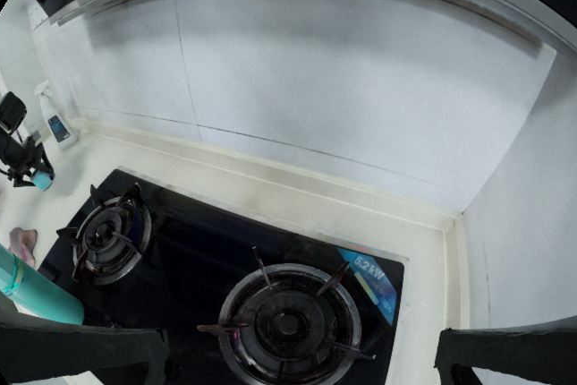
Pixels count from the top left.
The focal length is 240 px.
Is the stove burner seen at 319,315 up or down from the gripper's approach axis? It's down in the gripper's frame.
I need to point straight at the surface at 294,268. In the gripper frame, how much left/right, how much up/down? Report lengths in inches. It's 1 in left and 2 in down in the gripper's frame.
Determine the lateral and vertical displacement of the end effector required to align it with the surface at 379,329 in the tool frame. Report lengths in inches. The alignment correction needed for the surface at 379,329 in the gripper frame is 5 in right and 6 in down.
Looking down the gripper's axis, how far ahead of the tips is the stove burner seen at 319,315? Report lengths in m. About 0.26 m, forward only.
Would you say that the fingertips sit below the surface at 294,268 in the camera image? Yes.
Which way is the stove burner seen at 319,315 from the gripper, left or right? My answer: right.
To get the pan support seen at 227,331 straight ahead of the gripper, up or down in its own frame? It's down.
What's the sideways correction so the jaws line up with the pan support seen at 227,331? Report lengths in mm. 107 mm left.
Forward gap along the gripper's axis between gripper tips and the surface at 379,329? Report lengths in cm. 27 cm.
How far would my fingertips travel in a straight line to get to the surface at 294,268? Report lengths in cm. 33 cm.
